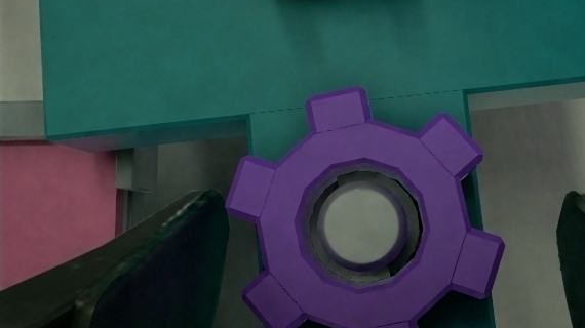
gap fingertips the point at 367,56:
31 mm
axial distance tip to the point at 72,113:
21 mm
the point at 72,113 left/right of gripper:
left
